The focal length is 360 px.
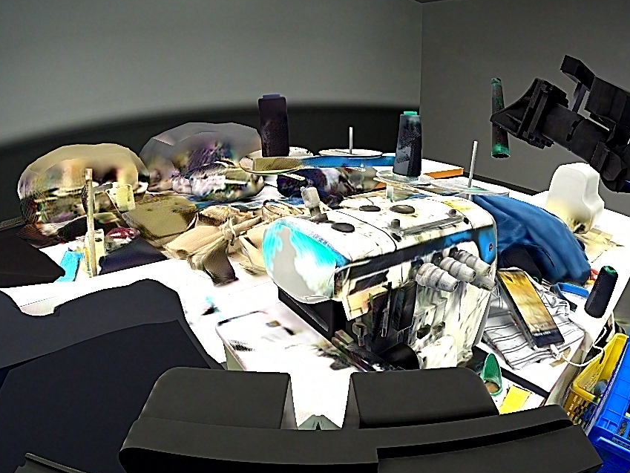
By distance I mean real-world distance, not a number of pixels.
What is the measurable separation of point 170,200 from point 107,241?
0.980ft

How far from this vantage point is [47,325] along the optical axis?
44.9 cm

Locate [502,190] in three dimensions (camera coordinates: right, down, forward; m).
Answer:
(0.297, -0.075, 0.508)

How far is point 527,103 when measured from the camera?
17.85 inches

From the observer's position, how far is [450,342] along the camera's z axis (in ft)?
1.149

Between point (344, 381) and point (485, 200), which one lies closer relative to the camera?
point (344, 381)

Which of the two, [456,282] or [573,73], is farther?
[573,73]

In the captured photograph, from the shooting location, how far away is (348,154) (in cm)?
69.5

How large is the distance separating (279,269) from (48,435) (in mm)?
293

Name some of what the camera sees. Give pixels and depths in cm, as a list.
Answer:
- smartphone [523, 304]: 51.0 cm
- thread stand [370, 158]: 64.5 cm

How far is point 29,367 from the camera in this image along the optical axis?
1.045ft

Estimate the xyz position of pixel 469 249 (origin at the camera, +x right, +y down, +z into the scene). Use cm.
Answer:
(17.5, 1.4, 37.8)

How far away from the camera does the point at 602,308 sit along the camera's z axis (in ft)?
1.677

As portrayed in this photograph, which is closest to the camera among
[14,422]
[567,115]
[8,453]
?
[8,453]

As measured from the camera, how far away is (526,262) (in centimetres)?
62.1

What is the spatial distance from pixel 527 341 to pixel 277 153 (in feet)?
1.782

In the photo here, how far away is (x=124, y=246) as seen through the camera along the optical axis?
795 millimetres

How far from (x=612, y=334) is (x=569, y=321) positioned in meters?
0.606
